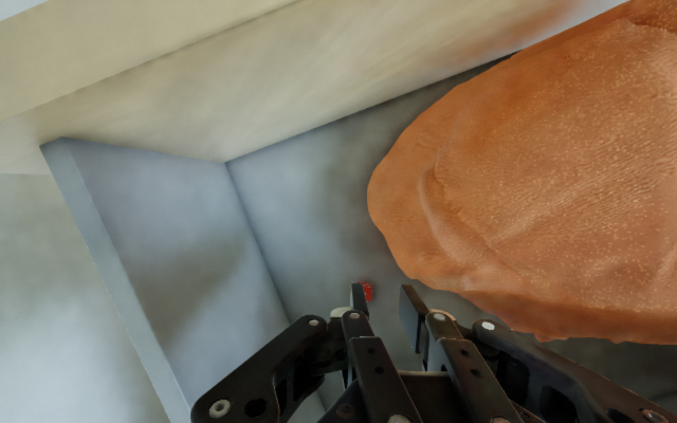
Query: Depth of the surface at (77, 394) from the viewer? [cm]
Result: roughly 17.3 cm
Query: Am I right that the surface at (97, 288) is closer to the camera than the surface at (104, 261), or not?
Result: no
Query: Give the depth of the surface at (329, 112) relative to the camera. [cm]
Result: roughly 22.7 cm
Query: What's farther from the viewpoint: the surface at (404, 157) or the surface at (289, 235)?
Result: the surface at (289, 235)
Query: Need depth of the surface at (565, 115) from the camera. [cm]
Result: roughly 14.1 cm
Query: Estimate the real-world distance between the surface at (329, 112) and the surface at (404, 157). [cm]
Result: roughly 7.6 cm
